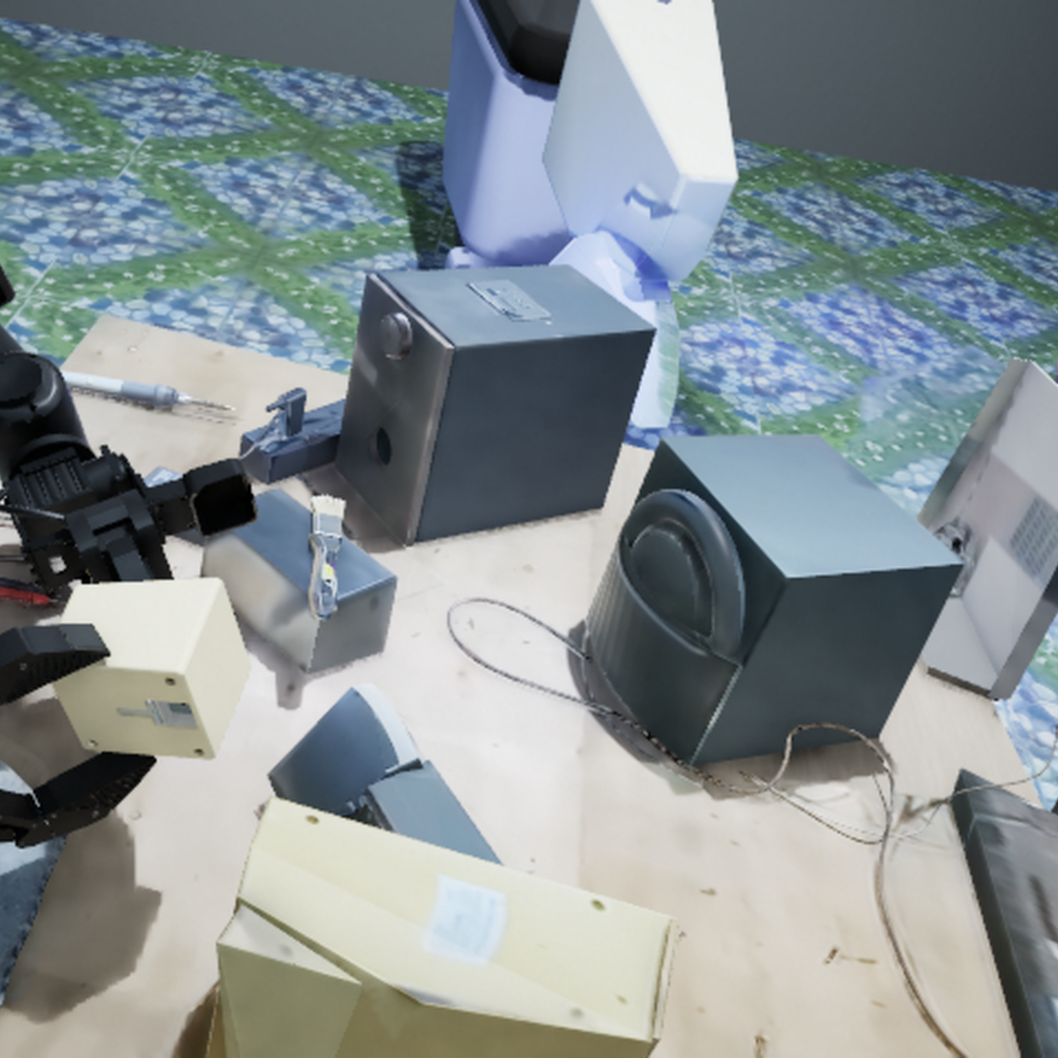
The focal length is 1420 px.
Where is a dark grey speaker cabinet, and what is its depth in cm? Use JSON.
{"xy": [521, 382], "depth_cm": 136.7}
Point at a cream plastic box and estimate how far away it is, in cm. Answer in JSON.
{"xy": [122, 704], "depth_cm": 86.5}
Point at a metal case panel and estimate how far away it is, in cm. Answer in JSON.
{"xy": [1003, 490], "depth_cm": 150.7}
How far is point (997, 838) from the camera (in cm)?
120.5
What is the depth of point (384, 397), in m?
1.389
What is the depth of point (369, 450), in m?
1.426
